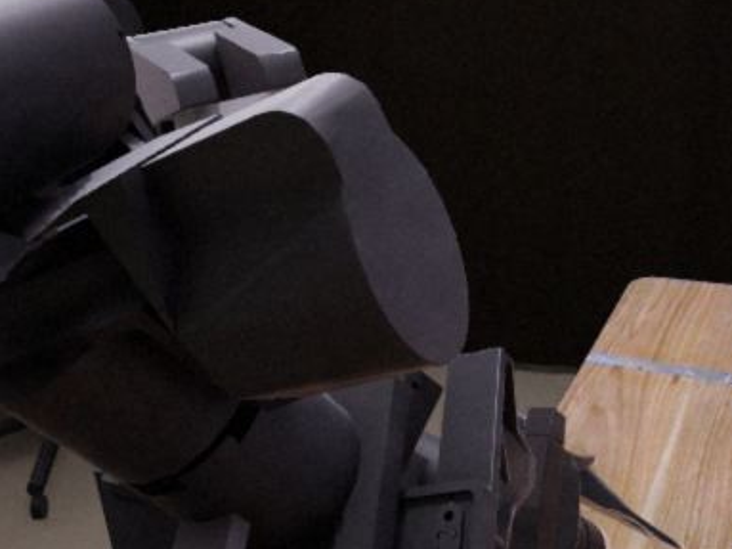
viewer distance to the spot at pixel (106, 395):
238 mm
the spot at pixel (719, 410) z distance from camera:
907 mm
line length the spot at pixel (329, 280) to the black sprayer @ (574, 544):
311 mm
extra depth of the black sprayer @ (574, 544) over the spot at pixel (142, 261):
249 mm
